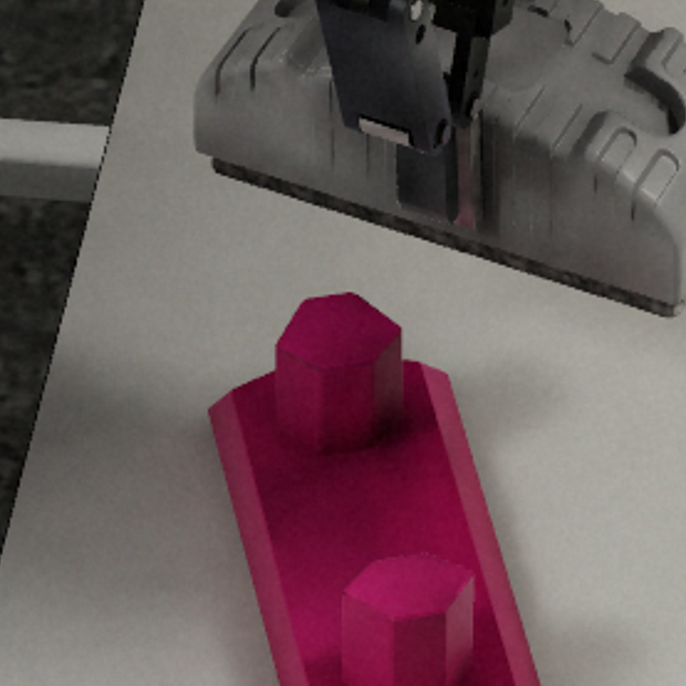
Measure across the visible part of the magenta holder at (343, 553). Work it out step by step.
True span: about 6.5 cm
Edge pixels: (243, 540), (477, 476)
Span in pixels = sqrt((477 - 243)^2 + (540 - 476)^2) = 243 px
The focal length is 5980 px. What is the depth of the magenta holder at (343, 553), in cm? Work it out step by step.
Depth = focal length * true span / span in pixels = 5980 * 6.5 / 243 = 160.0 cm
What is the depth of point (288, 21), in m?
1.541
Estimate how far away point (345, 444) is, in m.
1.591
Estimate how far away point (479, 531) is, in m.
1.581
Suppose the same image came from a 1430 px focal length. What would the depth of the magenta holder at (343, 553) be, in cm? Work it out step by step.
Depth = focal length * true span / span in pixels = 1430 * 6.5 / 243 = 38.3 cm
